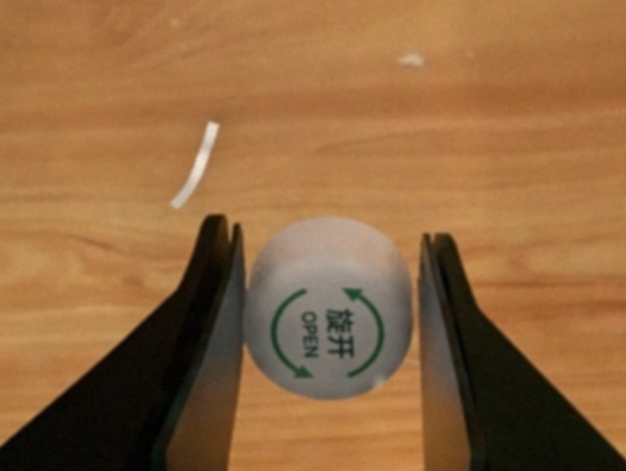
The thin white scrap at <197, 169> sits 0.320 metres from the camera.
The surface at <313, 233> sits 0.192 metres from the camera.
The surface at <295, 54> sits 0.301 metres from the camera.
